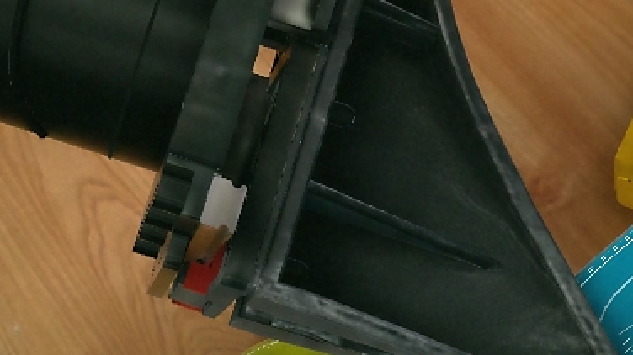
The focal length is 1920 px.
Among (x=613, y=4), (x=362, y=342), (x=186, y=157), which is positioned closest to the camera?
(x=186, y=157)

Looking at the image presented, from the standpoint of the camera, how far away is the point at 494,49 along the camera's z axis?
66.2cm

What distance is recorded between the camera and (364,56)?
391 mm

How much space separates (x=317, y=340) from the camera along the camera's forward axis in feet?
1.301

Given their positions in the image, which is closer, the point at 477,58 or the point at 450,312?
the point at 450,312

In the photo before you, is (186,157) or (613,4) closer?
(186,157)

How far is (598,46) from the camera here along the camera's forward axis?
65.7cm

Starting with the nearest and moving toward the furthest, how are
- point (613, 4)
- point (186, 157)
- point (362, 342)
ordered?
point (186, 157), point (362, 342), point (613, 4)

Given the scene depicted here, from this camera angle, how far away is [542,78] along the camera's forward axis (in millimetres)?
656

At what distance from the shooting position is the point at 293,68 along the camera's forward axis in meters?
0.368

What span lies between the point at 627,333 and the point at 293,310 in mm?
76

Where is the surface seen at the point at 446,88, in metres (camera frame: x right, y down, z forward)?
(0.027, -0.018, 0.391)

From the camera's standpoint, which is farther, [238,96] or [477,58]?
[477,58]

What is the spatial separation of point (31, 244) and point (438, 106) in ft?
0.981

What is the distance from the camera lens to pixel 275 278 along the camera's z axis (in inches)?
14.23

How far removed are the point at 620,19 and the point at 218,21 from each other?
0.324 m

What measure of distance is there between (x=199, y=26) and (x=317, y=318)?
6.0cm

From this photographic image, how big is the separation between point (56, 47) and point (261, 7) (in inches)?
1.60

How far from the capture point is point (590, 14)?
0.661 meters

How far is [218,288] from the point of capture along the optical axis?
1.214ft

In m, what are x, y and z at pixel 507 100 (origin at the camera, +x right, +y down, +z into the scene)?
(0.065, -0.026, 0.655)

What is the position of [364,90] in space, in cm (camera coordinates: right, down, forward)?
(1.0, -1.8, 39.0)

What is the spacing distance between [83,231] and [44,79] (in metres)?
0.293
